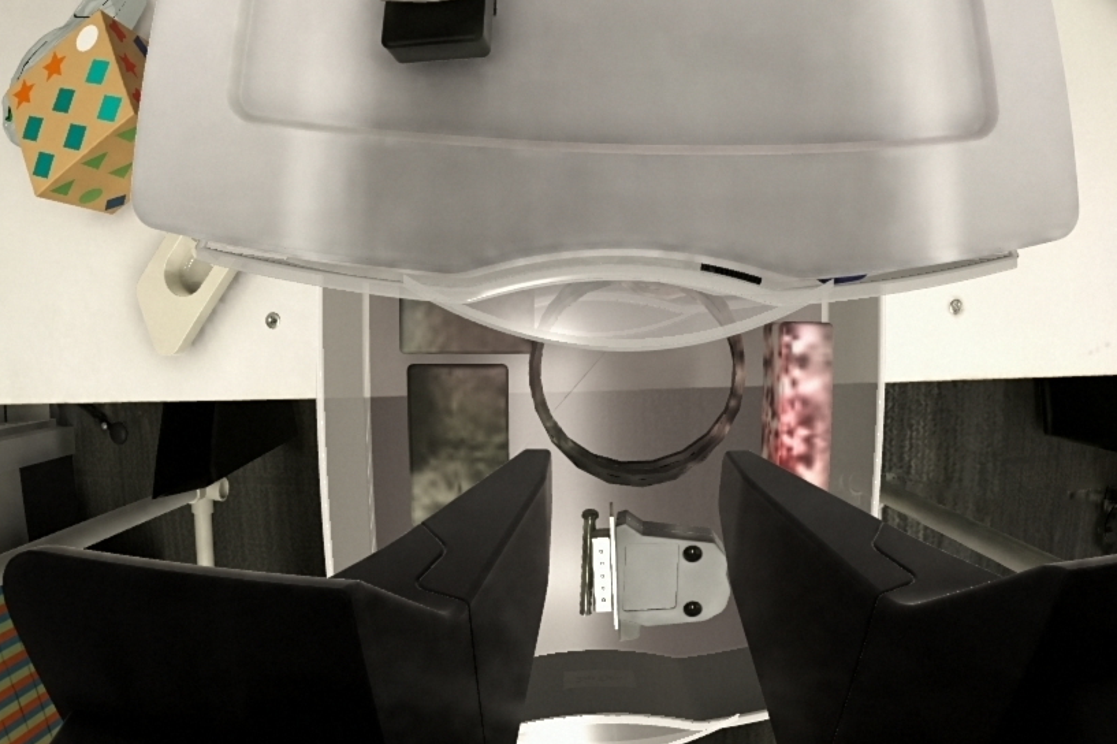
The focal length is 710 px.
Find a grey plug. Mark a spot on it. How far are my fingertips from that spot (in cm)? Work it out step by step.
Where the fingertips would meet: at (636, 482), depth ≈ 11.1 cm
Grey plug: at (659, 579), depth ≈ 20.6 cm
Forward = object depth - fingertip depth = 20.6 - 11.1 = 9.5 cm
Right of the fingertips ≈ 1.4 cm
Down from the fingertips ≈ 4.4 cm
Distance = √(forward² + right² + down²) = √(9.5² + 1.4² + 4.4²) = 10.6 cm
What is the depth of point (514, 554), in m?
0.076
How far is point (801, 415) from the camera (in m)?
0.201
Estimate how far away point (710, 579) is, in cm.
20.6
